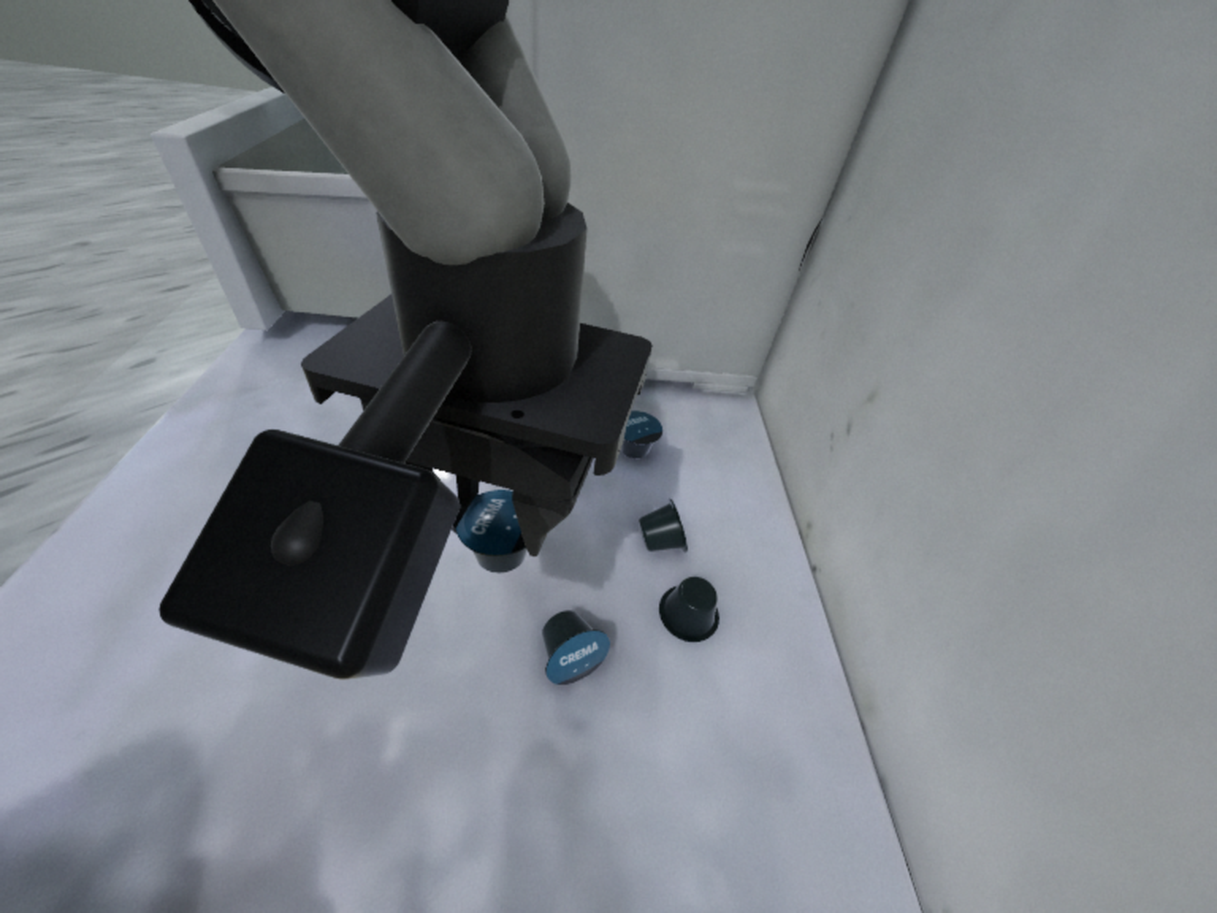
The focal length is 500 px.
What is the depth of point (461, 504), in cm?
23.2
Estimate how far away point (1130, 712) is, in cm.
15.4
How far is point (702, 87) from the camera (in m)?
0.318
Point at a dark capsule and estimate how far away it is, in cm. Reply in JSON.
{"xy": [661, 520], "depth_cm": 33.4}
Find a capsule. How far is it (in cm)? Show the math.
Pixel: (579, 641)
Edges: (548, 679), (587, 623)
Apparent size = √((587 − 548)² + (679 − 623)²) = 68 px
Real size ≈ 3.5 cm
Depth = focal length × real size / apparent size = 500 × 3.5 / 68 = 25.7 cm
